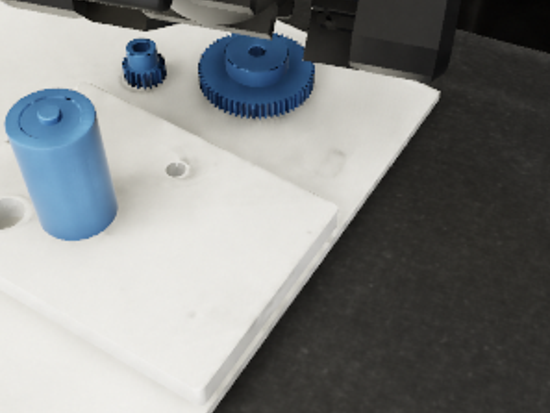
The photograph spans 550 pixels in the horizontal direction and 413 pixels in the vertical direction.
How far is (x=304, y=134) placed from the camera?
398mm

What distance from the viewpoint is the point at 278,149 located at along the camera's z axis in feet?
1.284

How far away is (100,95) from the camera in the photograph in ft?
1.295

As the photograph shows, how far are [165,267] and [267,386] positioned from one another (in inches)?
2.56

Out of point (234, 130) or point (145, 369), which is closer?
point (145, 369)

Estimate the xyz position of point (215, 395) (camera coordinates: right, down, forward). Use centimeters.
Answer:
(-2.2, 7.4, 31.1)

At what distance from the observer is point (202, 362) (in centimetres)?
30.4

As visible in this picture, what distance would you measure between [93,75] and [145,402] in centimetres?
19.1

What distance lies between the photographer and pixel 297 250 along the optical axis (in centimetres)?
33.6

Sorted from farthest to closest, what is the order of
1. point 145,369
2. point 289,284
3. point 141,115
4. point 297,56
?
point 297,56
point 141,115
point 289,284
point 145,369

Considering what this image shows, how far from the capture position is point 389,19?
11.13 inches

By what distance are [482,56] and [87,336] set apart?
27.5cm

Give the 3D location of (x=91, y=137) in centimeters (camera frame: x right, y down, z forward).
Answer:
(-6.9, -2.7, 30.3)

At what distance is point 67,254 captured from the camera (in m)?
0.336

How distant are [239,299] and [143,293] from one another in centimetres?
3.9

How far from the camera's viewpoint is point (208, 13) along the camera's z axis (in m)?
0.271

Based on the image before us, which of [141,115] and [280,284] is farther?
[141,115]
